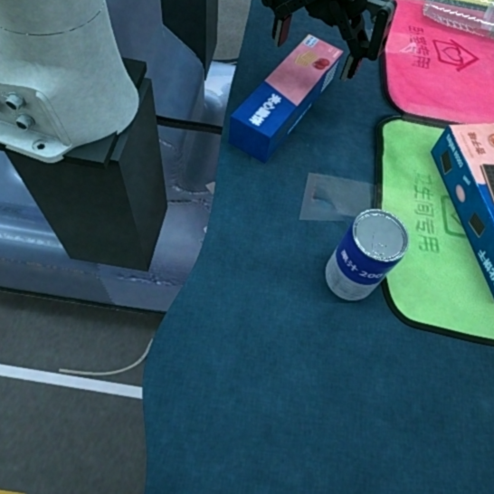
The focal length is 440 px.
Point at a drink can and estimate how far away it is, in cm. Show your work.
Location: (353, 270)
Endpoints: (343, 235), (387, 274)
Size in the image = √((387 − 343)² + (274 − 235)²) = 59 px
Real size ≈ 5.1 cm
Depth = focal length × real size / size in the image = 440 × 5.1 / 59 = 38.0 cm
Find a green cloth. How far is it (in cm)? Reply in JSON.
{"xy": [428, 277], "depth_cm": 48.4}
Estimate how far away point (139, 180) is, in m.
0.622
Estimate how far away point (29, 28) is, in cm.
38.6
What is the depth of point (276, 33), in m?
0.523
